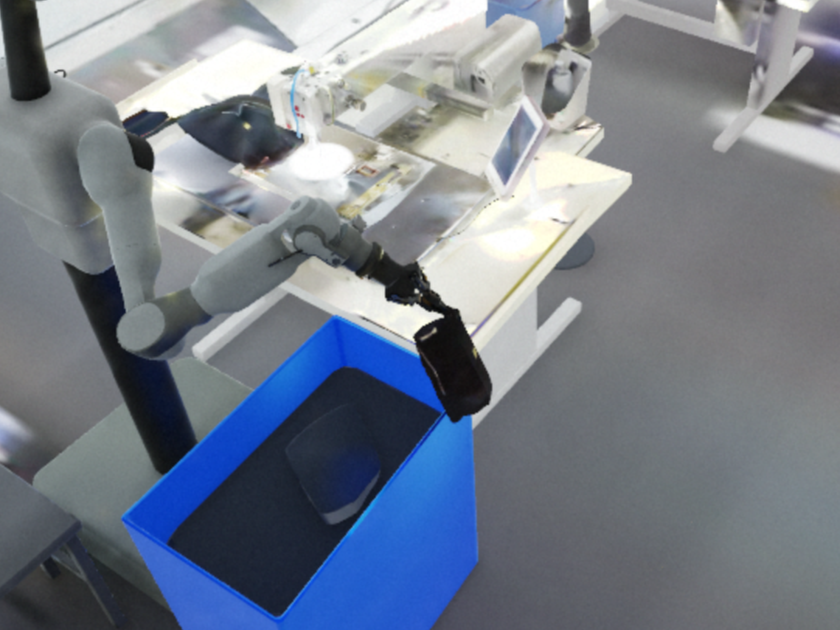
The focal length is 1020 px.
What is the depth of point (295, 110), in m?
2.61
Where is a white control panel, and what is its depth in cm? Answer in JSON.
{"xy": [520, 143], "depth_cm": 251.4}
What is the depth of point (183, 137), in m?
2.91
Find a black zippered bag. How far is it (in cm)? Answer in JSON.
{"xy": [444, 340], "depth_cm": 199.2}
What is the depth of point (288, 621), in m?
1.90
